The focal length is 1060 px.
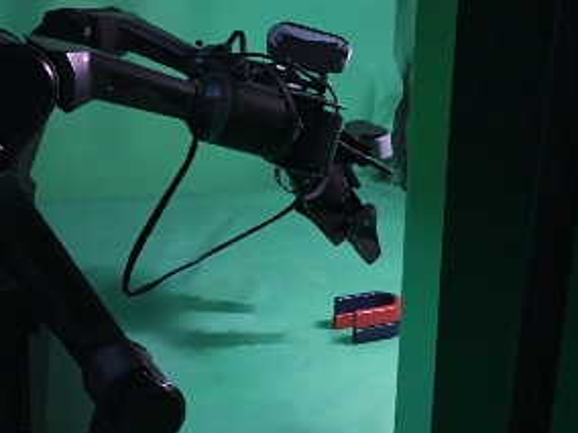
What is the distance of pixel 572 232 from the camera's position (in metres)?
0.497

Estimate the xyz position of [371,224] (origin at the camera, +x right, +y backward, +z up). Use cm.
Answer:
(9.6, -122.6, -1.0)

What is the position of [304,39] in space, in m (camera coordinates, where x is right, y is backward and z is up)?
(0.015, -0.999, 0.167)

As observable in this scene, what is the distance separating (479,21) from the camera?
1.880 feet

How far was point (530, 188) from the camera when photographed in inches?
24.01

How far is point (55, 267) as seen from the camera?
0.812 meters

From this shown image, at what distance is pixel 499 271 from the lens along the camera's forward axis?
0.615 m

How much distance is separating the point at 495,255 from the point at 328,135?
29.1 centimetres

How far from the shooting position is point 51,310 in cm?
82.2

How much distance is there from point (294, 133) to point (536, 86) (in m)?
0.284

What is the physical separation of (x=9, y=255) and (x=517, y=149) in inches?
15.67

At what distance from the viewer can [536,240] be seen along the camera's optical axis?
0.500m

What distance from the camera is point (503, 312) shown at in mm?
627

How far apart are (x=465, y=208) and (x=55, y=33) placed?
772 millimetres
